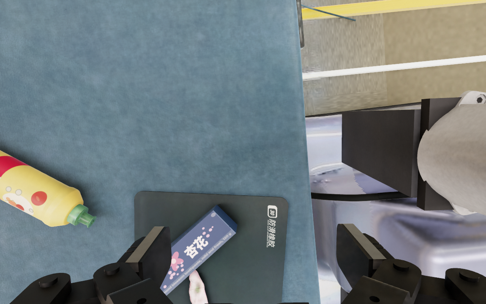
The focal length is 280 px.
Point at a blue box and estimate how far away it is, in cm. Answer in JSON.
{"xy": [194, 238], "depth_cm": 41.6}
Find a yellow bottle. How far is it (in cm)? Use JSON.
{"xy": [51, 209], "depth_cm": 39.2}
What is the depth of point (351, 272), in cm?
12.3
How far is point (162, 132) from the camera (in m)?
0.437
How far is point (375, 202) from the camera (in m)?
0.602
